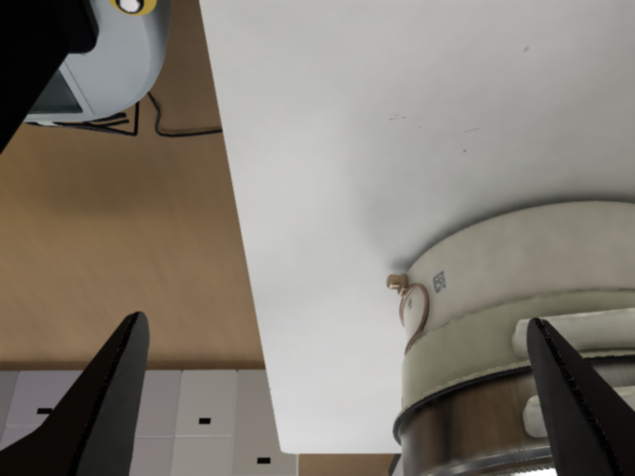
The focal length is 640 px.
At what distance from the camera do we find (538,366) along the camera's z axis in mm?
112

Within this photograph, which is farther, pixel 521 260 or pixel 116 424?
pixel 521 260

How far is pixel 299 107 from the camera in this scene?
0.435 metres

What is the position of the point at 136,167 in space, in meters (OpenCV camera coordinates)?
(-0.464, -0.181, 1.647)

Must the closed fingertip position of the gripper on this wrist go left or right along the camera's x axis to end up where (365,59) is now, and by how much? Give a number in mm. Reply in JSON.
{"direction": "right", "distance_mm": 26}

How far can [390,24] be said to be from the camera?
37.8 cm

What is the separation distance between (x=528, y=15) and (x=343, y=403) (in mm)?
703

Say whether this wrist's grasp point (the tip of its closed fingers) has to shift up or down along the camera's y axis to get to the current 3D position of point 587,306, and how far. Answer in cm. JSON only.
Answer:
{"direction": "down", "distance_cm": 3.6}

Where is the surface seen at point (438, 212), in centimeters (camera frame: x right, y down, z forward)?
(10.2, -2.1, 54.2)

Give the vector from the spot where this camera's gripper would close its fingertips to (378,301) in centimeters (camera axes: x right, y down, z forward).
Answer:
(6.0, 5.3, 55.8)

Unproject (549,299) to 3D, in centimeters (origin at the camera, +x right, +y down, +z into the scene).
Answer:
(17.2, 4.6, 47.6)

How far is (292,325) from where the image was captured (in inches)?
28.65

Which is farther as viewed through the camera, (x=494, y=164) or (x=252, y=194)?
(x=252, y=194)

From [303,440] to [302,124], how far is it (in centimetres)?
80.9

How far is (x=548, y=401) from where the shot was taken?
0.106 metres

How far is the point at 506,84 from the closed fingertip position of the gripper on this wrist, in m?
0.341

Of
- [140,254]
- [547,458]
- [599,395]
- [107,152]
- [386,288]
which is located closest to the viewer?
[599,395]

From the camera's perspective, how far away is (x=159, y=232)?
1.905 metres

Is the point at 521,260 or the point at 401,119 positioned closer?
the point at 401,119

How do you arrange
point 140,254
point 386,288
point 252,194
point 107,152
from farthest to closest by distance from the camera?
point 140,254
point 107,152
point 386,288
point 252,194

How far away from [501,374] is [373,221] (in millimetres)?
169

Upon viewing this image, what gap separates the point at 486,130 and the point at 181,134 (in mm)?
1174

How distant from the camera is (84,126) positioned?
1251 mm

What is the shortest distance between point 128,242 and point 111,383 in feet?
6.333

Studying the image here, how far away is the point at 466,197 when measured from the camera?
1.720 feet

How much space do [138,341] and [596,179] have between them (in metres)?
0.470

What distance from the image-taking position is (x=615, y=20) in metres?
0.377
